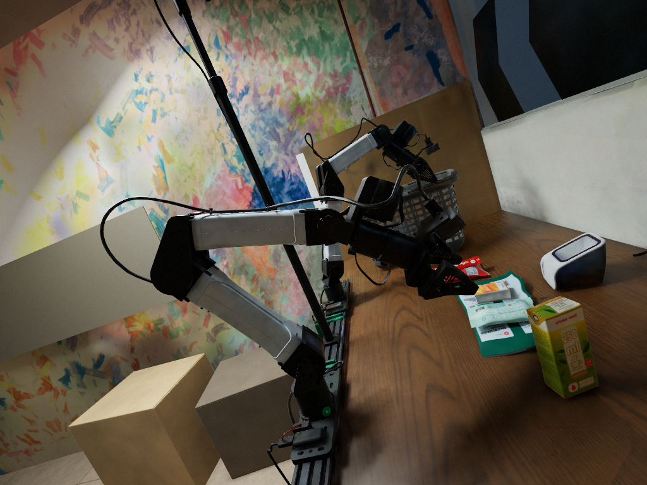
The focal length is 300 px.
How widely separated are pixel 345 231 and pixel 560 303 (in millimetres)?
319

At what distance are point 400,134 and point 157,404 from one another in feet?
5.09

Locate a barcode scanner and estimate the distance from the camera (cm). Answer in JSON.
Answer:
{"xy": [589, 266], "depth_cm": 63.8}

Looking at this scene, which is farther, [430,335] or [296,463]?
[430,335]

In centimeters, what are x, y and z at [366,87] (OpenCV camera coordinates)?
(20.1, -73.0, 143.0)

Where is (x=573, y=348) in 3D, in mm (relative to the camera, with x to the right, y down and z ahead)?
(346, 148, 421)

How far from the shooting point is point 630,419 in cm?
37.8

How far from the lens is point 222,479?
148.7cm

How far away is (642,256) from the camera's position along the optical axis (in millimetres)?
684

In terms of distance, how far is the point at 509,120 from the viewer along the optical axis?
113.0cm

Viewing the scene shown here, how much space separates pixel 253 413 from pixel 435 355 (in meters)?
1.11

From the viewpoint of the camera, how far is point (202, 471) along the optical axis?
4.919 feet

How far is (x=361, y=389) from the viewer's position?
2.004ft

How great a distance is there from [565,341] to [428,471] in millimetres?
258

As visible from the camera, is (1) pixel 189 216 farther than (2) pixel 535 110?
No

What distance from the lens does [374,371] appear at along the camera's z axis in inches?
25.54

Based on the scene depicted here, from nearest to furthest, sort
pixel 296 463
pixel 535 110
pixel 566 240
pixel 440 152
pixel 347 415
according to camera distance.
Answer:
pixel 296 463 < pixel 347 415 < pixel 566 240 < pixel 535 110 < pixel 440 152

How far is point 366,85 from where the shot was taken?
4.688 ft
